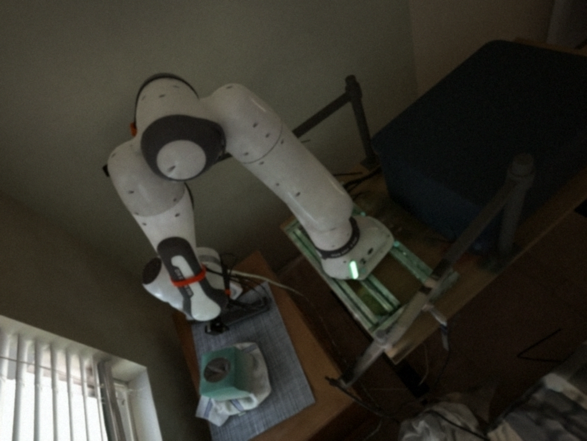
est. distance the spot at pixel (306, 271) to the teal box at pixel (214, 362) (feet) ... 3
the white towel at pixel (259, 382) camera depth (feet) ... 3
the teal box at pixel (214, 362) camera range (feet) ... 3
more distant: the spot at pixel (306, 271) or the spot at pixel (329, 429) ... spot at pixel (306, 271)
